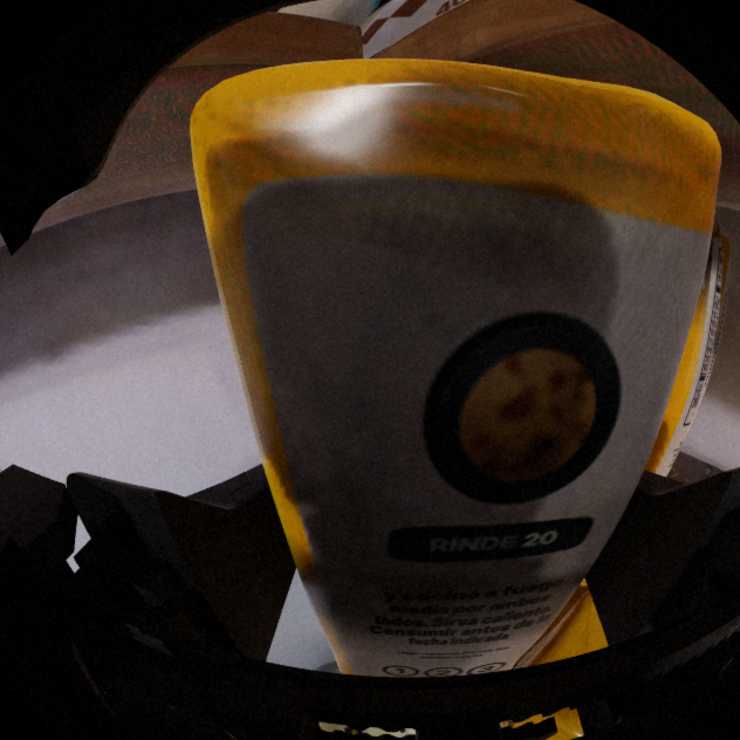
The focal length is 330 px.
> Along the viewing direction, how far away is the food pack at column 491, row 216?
about 2.9 centimetres
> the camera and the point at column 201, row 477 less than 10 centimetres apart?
no
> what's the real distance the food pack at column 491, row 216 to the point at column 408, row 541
about 4.6 centimetres
